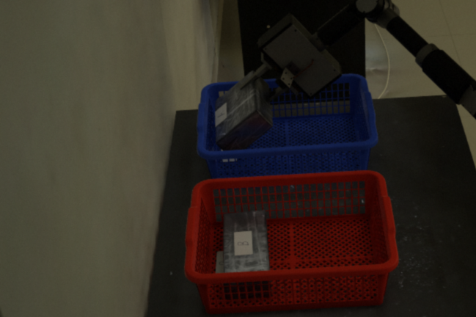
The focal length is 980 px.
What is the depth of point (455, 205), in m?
1.80
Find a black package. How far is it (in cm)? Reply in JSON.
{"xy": [238, 110], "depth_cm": 188.2}
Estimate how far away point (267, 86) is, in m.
1.97
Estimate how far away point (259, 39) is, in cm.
189.7
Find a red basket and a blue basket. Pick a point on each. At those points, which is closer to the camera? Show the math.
Red basket: pixel (196, 253), depth ≈ 160.5 cm
Blue basket: pixel (206, 133), depth ≈ 190.0 cm
Compare the depths: 160.5 < 190.0
Closer to the camera: red basket
